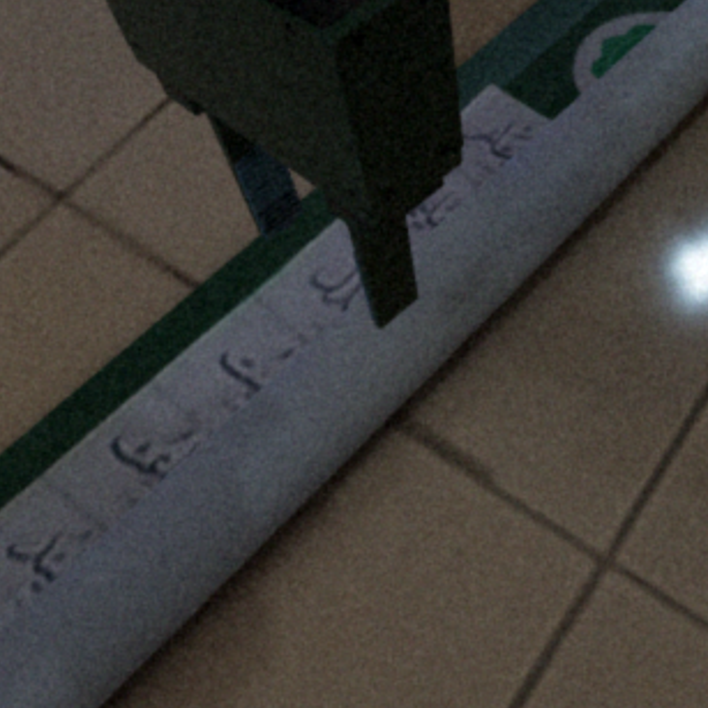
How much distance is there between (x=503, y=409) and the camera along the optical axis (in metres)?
0.44

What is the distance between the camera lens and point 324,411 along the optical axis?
1.343 feet

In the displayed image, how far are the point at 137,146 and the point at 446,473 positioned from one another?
31.1cm

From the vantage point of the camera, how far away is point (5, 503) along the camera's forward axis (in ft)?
1.45

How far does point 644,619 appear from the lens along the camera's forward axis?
15.01 inches

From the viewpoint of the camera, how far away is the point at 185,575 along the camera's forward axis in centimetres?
38.3

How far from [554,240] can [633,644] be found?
0.23m

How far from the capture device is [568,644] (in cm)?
38.0

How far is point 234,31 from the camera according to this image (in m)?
0.25

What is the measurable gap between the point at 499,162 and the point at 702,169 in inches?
5.20

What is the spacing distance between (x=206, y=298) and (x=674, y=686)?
33.1 centimetres

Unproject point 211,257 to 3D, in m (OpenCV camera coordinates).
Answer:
(-0.087, -0.059, 0.509)

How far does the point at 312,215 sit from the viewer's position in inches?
20.07

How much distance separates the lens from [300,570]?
0.41 metres

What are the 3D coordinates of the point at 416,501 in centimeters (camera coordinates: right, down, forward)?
(3.5, 7.9, 42.2)

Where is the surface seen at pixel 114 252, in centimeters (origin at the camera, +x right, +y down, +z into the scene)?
(-14.8, -6.3, 51.8)
